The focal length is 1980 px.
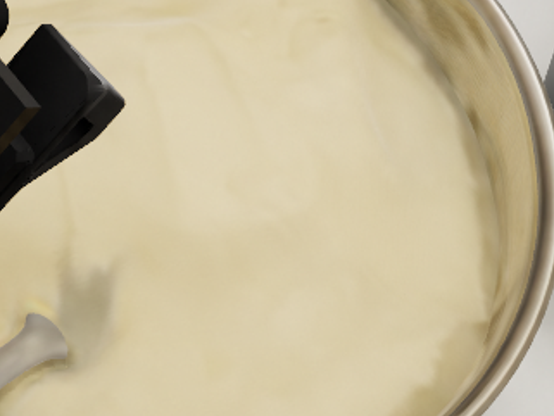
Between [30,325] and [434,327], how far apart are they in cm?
13.1

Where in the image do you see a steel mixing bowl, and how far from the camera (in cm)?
[520, 133], 65.7 cm

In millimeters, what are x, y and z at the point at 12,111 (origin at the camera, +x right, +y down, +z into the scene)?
(-54, -20, 410)

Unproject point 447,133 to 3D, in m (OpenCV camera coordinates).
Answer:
(0.059, -0.025, 0.683)

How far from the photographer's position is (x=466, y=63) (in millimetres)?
679

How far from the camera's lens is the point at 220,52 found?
64.7 centimetres

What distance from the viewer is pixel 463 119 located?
2.254 ft

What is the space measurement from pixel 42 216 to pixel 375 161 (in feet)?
0.366

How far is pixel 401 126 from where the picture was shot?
2.227ft

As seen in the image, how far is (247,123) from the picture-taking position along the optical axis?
2.082ft

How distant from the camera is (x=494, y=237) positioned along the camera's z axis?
669mm

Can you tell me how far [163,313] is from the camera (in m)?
0.617

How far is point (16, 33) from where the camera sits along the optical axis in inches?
25.34
